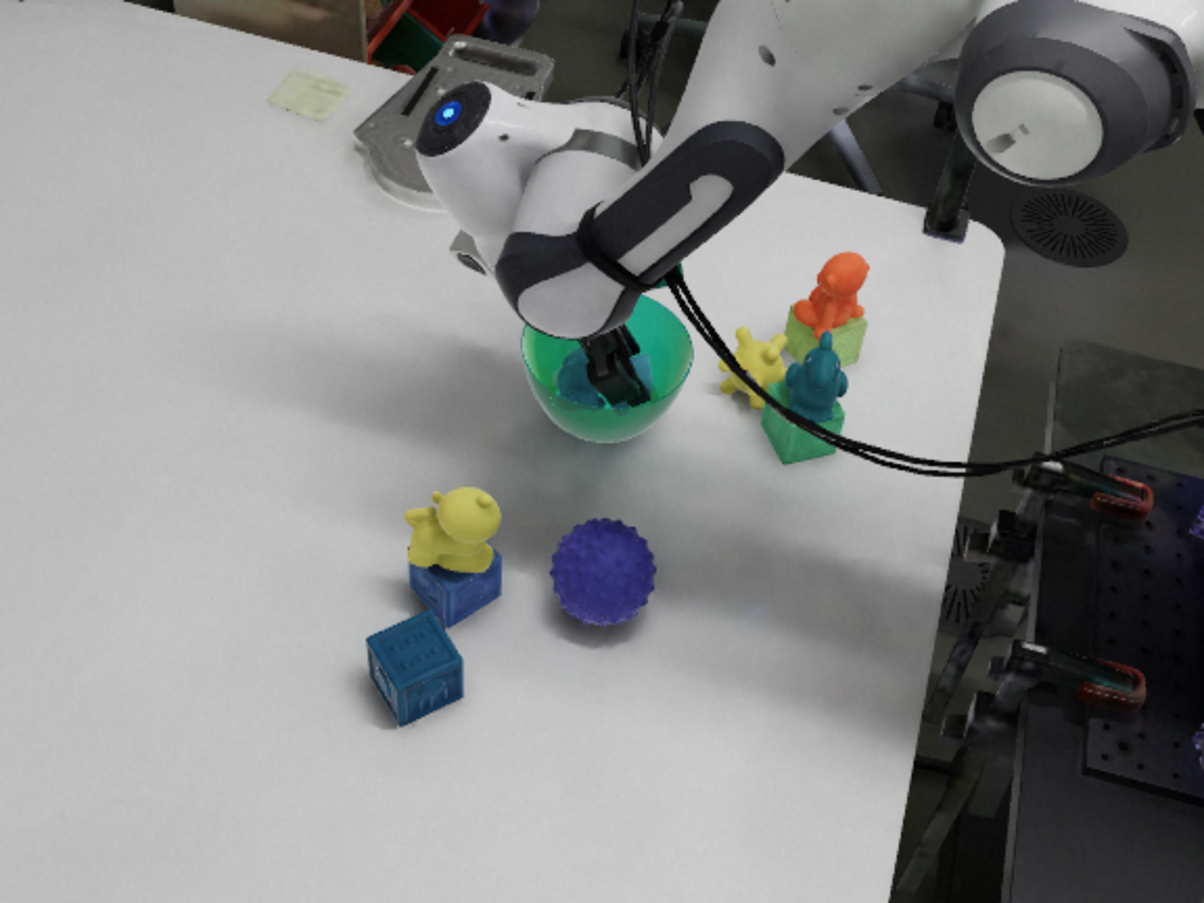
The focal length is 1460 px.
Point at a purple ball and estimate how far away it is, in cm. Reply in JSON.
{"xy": [607, 592], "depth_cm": 112.8}
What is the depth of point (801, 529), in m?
1.275
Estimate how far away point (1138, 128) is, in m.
0.741
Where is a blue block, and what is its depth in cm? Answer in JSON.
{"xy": [454, 590], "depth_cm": 113.2}
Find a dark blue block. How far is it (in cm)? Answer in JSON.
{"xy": [417, 676], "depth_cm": 107.0}
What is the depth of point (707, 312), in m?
1.441
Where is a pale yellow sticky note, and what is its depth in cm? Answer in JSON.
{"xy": [299, 99], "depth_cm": 157.8}
